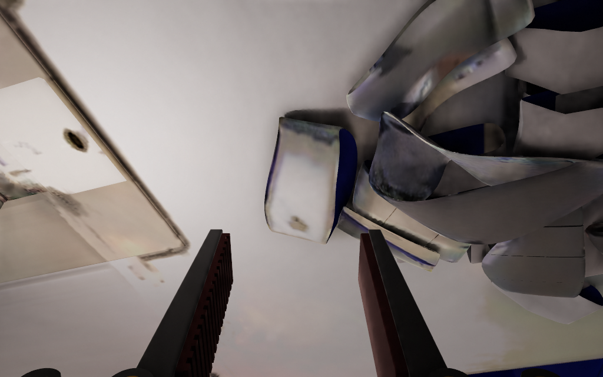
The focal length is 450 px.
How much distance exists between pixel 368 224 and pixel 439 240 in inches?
1.45

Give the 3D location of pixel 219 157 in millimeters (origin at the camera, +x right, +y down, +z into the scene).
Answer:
(-43, -16, 241)

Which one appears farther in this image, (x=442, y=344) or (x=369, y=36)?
(x=442, y=344)

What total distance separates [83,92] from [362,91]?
0.423ft

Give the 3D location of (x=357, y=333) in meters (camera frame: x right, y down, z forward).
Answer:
(0.047, 0.122, 0.383)

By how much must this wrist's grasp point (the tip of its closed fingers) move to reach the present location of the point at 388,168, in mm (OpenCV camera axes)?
(43, -35, 39)

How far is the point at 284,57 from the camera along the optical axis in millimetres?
200

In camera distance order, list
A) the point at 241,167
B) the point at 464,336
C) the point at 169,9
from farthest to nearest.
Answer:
the point at 464,336
the point at 241,167
the point at 169,9

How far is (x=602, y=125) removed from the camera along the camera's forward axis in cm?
18.0

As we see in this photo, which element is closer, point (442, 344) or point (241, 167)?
point (241, 167)

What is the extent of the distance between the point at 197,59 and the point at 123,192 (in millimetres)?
100

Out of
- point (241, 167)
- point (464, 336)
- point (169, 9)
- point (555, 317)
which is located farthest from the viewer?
point (464, 336)

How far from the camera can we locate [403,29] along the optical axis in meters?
0.189

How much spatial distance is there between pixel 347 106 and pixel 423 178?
51 mm

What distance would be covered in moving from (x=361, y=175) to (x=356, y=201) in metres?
0.019

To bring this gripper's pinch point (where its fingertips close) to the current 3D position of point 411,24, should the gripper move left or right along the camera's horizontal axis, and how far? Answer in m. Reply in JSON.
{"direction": "right", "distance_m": 0.046}

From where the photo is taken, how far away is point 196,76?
206mm

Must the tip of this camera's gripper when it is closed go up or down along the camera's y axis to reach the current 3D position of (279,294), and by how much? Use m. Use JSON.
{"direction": "down", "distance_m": 0.053}

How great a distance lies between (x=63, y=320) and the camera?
36.5 cm

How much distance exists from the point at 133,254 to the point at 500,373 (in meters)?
0.816

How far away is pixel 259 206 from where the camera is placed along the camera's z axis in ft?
0.882

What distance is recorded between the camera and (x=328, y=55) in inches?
7.84

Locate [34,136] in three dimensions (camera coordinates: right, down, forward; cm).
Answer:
(-13.5, -2.6, 22.9)

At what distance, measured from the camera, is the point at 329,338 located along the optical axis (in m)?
0.389

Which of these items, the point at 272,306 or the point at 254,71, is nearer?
the point at 254,71

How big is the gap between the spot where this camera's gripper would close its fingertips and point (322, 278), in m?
0.154

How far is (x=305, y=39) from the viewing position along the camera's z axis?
194 millimetres
